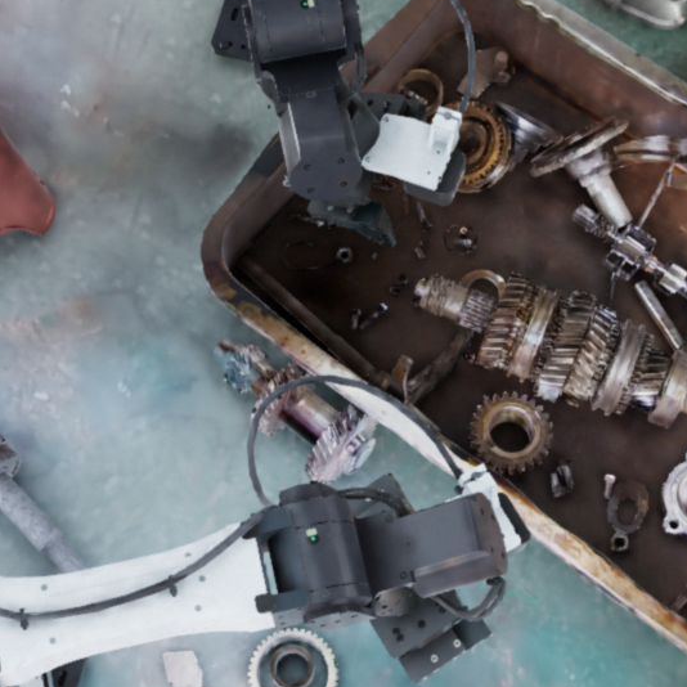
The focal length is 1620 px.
Q1. Taking 2.2 metres as the threshold, is the flat metal ring at column 619, row 493 beyond it from the camera?
A1. No.

Q2. does pixel column 273, row 422 sit further than 2.2 metres away from the lens
A2. No.

Q3. How far is the steel gear shaft at column 583, row 358 from me, looking through this camera in m? Round it.
A3. Approx. 1.5 metres.

